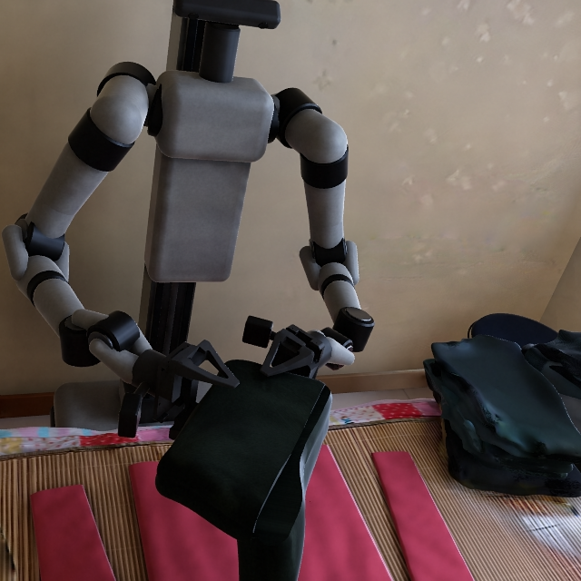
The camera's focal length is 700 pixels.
Tell me the distance from the camera to the dark green folded garment located at column 251, row 448. Measure in metres. Just the number.
Answer:
0.86
distance from the folded dark clothing located at column 543, row 467 to the dark green folded garment located at column 251, row 448 (metres)? Just the number.
Answer:
0.71
How far do you reckon the surface at column 279, row 201 is from the folded black clothing located at column 475, row 471 (metres)? Just the number.
Answer:
0.87
How far away from the viewer does the surface at column 279, row 201 sit (metres)? Just the number.
Answer:
1.85
Find the depth of the surface at column 328, row 249. Measure in metres. Just the number.
Answer:
1.40
